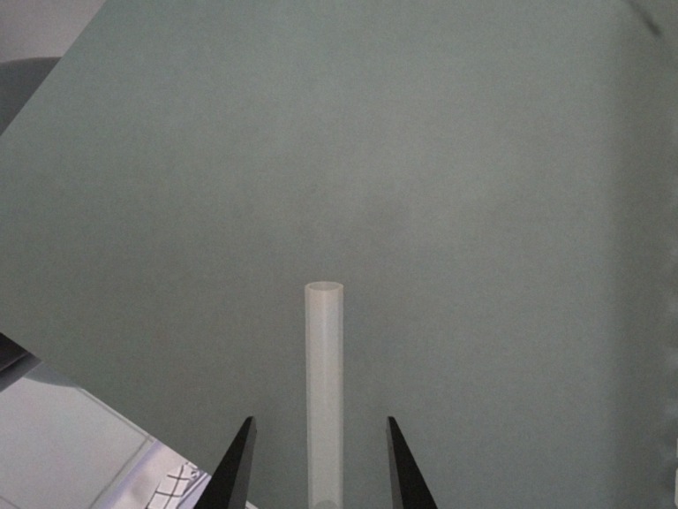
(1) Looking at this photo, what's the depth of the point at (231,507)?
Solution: 76 mm
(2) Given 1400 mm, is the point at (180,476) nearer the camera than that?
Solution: Yes
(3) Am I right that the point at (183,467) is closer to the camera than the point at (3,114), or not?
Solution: No
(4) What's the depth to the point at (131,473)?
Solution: 760 mm
